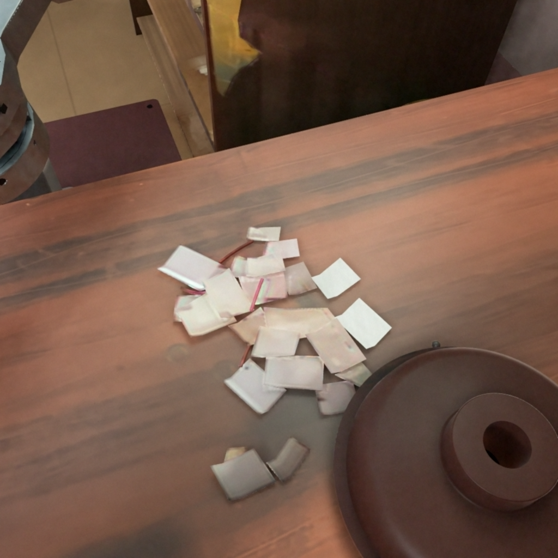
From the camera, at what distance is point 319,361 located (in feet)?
1.088

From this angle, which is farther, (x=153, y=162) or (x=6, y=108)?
(x=153, y=162)

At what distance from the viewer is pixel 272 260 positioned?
0.367m

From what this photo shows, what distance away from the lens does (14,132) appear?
0.248 meters

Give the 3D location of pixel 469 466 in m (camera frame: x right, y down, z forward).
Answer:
(0.081, 0.080, 0.242)

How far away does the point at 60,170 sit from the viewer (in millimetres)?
1052

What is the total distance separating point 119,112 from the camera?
3.751 ft

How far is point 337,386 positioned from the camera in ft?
1.061

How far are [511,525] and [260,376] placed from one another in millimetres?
146

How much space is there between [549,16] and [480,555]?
1088 millimetres

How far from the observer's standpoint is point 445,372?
0.946 feet

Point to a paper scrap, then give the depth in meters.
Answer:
(267, 337), 0.337 meters

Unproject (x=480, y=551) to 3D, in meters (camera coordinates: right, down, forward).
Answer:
(0.086, 0.116, 0.242)

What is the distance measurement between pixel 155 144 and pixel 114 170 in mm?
98

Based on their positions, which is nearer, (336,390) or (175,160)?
(336,390)

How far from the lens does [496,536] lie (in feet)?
0.803

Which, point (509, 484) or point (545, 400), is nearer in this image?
point (509, 484)
